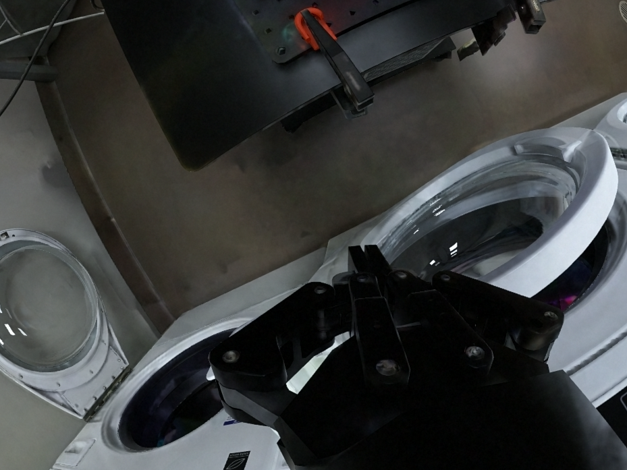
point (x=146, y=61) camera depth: 283 mm
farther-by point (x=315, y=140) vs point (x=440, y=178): 369 mm
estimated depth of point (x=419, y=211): 664 mm
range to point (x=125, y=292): 1120 mm
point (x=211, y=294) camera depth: 1244 mm
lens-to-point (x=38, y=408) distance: 558 mm
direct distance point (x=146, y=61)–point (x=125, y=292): 1105 mm
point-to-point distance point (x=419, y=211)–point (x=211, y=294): 923 mm
